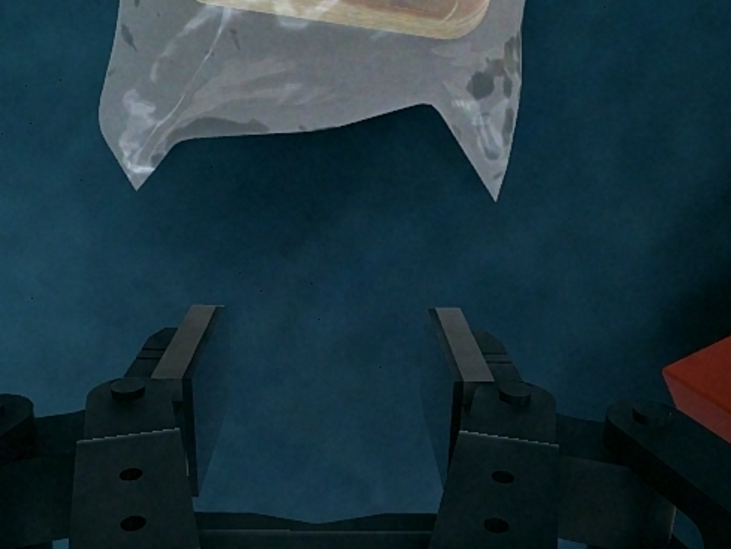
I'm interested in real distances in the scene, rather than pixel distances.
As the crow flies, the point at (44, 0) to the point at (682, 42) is 16.9 cm.
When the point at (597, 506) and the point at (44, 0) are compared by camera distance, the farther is the point at (44, 0).
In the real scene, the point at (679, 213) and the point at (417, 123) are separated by 7.7 cm, point to point.
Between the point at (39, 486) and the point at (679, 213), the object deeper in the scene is the point at (679, 213).
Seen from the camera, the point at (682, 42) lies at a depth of 20.6 cm.
